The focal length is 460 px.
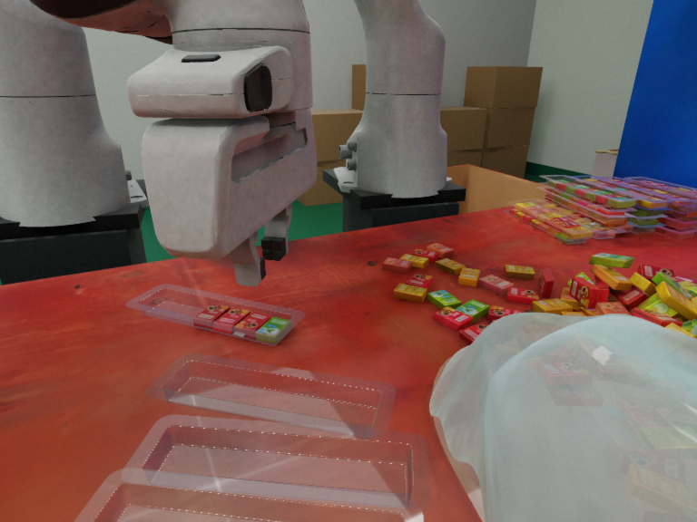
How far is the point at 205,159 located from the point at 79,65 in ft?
1.308

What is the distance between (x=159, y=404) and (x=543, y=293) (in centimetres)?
31.0

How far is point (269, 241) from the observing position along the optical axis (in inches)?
14.69

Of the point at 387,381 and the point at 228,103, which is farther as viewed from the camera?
the point at 387,381

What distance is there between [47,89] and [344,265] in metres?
0.374

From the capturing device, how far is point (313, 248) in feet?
1.641

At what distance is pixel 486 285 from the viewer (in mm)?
408

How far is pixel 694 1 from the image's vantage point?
563 millimetres

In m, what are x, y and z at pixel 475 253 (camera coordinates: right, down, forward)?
(0.136, -0.008, 0.492)

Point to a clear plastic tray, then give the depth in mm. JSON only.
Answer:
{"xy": [167, 304], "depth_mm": 375}

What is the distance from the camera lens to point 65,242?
0.537 m

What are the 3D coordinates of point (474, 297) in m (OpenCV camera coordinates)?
(0.108, 0.032, 0.394)

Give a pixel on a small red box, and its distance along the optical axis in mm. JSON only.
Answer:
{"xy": [449, 315], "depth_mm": 349}

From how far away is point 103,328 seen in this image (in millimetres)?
342

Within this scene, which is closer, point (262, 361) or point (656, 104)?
point (262, 361)

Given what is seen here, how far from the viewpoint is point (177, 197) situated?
243mm

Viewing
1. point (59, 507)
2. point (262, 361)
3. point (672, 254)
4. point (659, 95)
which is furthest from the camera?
point (659, 95)

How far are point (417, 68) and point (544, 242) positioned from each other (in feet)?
0.930

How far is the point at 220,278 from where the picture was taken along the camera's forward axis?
426mm
